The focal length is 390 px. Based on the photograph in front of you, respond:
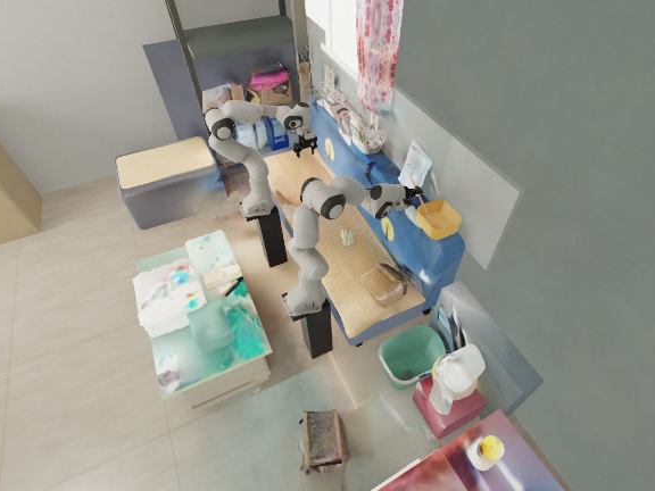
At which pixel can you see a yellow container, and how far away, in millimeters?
(448, 217), 2044 millimeters

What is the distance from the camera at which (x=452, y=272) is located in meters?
2.100

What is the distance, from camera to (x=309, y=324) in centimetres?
208.7

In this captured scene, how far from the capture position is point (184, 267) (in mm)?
2181

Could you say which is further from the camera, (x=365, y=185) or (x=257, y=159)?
(x=365, y=185)

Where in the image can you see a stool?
(328,432)

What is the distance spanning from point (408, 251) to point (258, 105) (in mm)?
1156

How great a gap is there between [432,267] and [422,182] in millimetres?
477

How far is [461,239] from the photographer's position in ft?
6.479

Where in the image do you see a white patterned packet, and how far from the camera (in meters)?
(163,286), 2.097 meters

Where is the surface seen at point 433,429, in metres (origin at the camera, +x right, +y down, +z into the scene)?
(0.570, 0.986, 2.034)

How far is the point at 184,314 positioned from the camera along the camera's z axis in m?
2.025

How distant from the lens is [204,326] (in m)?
1.971

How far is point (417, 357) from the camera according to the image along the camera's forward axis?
236.6 centimetres

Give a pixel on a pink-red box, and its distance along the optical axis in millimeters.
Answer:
[465, 414], 1931 millimeters

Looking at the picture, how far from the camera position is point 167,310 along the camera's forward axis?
198.9 centimetres

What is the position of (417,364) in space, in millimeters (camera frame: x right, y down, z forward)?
(555, 731, 2337)

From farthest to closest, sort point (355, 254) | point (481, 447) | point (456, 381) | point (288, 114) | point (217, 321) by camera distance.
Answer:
1. point (355, 254)
2. point (288, 114)
3. point (217, 321)
4. point (456, 381)
5. point (481, 447)

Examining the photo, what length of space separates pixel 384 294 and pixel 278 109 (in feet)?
3.952

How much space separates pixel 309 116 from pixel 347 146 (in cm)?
47.7

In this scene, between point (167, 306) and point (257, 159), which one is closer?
point (167, 306)
